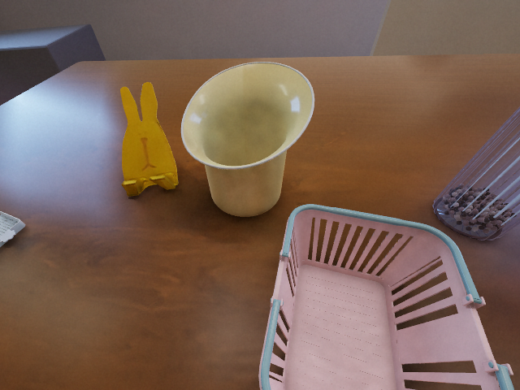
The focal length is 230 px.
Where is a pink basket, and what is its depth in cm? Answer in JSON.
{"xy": [369, 353], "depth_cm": 20.4}
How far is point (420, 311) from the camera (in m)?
0.19
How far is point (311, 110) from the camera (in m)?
0.24
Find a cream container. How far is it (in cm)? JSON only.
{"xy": [240, 127], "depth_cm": 33.4}
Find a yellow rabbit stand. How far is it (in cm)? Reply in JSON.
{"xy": [140, 170], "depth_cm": 36.4}
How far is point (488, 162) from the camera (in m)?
0.23
